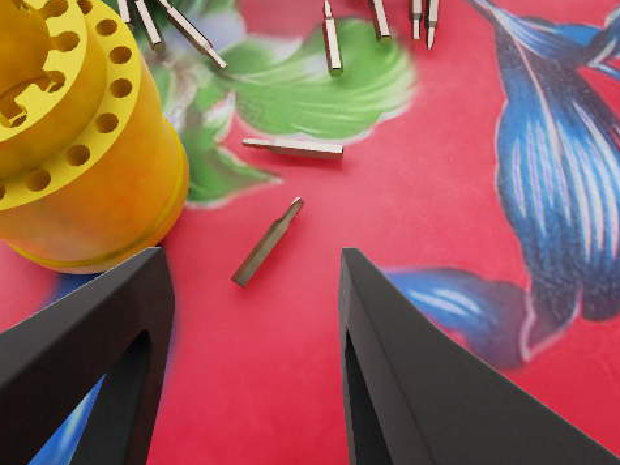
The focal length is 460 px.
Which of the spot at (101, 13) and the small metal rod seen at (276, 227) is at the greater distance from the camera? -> The small metal rod seen at (276, 227) is deeper.
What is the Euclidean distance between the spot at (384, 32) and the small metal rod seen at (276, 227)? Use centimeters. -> My estimate is 6.8 cm.
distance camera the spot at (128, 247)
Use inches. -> It's about 4.3 in away.
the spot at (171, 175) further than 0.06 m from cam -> yes
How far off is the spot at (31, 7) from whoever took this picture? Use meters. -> The spot at (31, 7) sits about 0.080 m away.
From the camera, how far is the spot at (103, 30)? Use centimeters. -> Maybe 9.1 cm.
